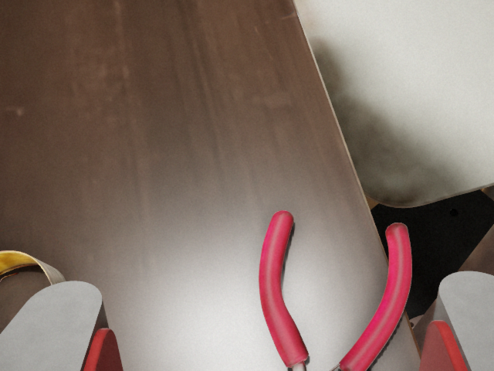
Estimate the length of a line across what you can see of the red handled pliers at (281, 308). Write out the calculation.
Actual size ≈ 6.3 cm
Edges: (272, 217), (288, 366)
Size in the image = √((288 - 272)² + (366 - 217)²) = 150 px
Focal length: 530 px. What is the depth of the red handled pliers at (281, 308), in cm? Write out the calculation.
Distance from the camera = focal length · actual size / size in the image = 530 · 6.3 / 150 = 22.3 cm
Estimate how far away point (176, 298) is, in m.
0.229
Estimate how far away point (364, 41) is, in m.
0.682
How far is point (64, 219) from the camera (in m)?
0.253
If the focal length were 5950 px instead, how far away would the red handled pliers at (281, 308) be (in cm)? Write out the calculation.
Distance from the camera = focal length · actual size / size in the image = 5950 · 6.3 / 150 = 249.9 cm
